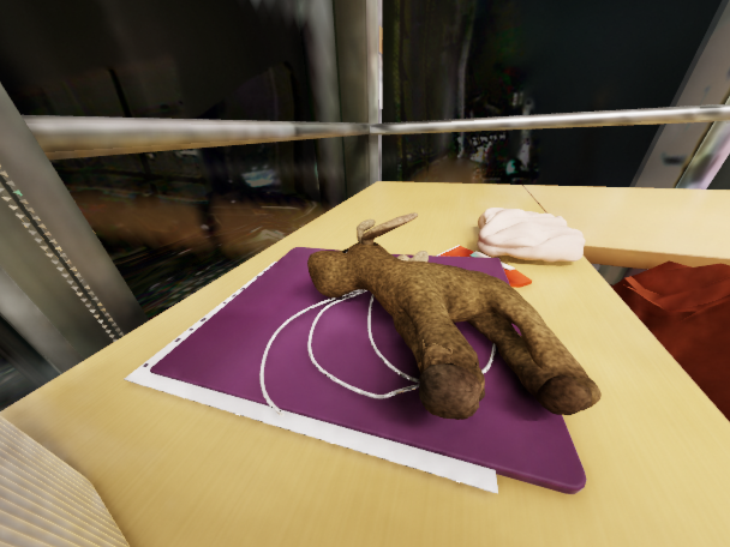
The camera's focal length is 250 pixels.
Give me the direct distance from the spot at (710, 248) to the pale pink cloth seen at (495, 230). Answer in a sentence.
The straight-line distance between the spot at (710, 248) and the pale pink cloth seen at (495, 230) is 30.2 cm.

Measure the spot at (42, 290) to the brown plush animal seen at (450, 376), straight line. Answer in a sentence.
From the spot at (42, 290) to the brown plush animal seen at (450, 376) it is 33.5 cm.

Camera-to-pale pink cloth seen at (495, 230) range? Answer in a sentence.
From the lens, the pale pink cloth seen at (495, 230) is about 34.6 cm away.

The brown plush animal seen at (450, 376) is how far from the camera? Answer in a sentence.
The depth of the brown plush animal seen at (450, 376) is 11.9 cm.

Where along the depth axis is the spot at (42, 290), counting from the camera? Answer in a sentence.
Measured from the camera, the spot at (42, 290) is 20.9 cm away.

